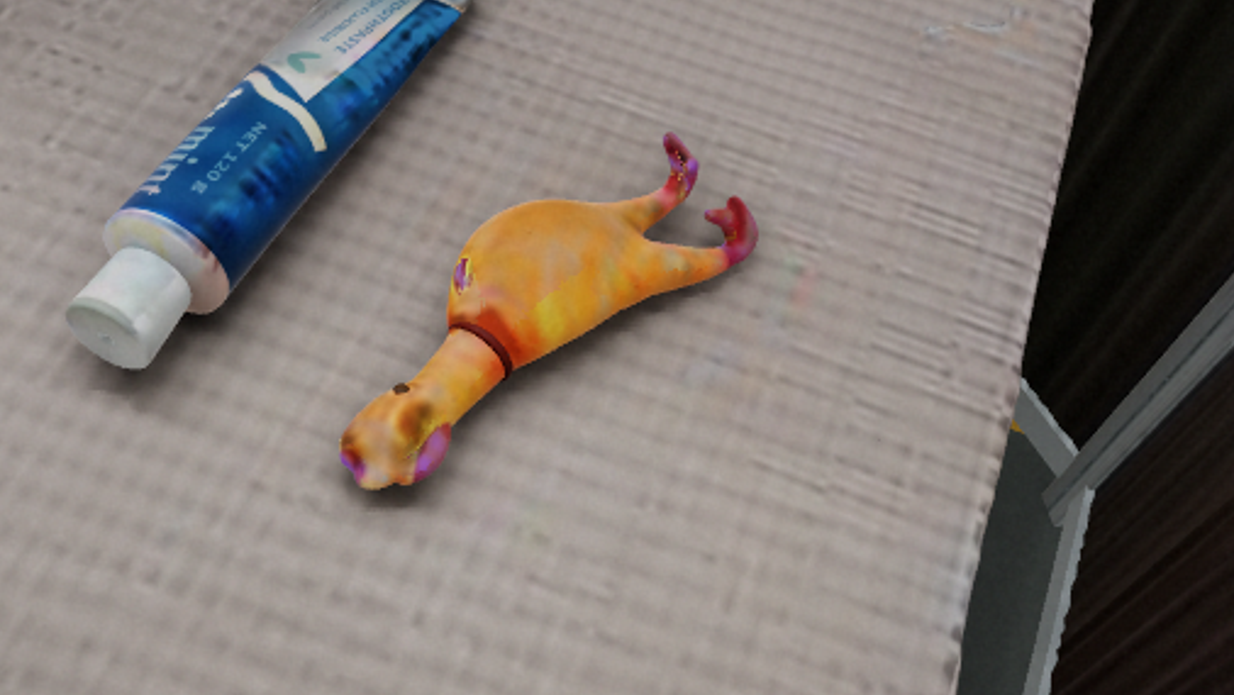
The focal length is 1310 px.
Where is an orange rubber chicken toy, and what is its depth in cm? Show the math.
Position in the image: (579, 269)
Edges: (474, 232), (554, 348)
Size in the image = √((554 - 474)² + (348 - 232)²) = 141 px
True size ≈ 4.0 cm
Depth = focal length · true size / size in the image = 1310 · 4.0 / 141 = 37.2 cm
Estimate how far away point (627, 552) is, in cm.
36.8
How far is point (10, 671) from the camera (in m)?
0.319
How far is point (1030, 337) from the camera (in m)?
1.195
